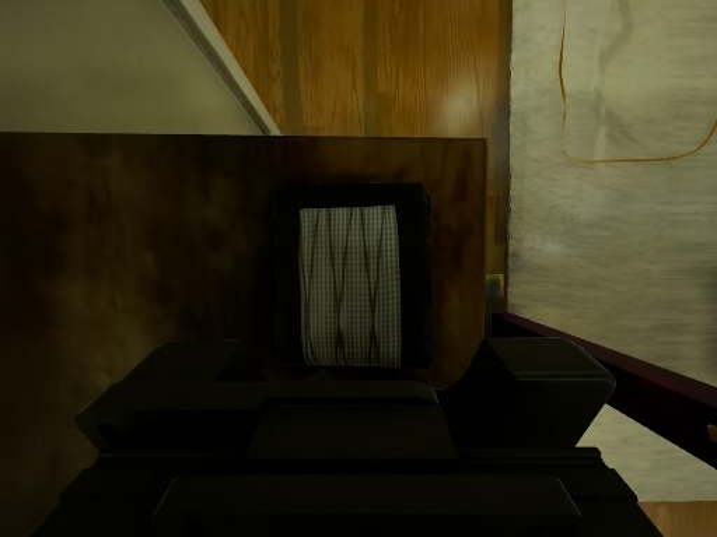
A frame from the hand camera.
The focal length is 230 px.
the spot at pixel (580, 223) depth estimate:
901 mm
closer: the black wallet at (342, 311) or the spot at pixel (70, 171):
The black wallet at (342, 311)
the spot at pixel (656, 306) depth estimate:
911 mm
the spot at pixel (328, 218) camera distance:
132 mm
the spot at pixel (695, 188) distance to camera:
895 mm
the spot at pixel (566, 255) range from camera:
906 mm
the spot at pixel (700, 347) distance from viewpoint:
916 mm
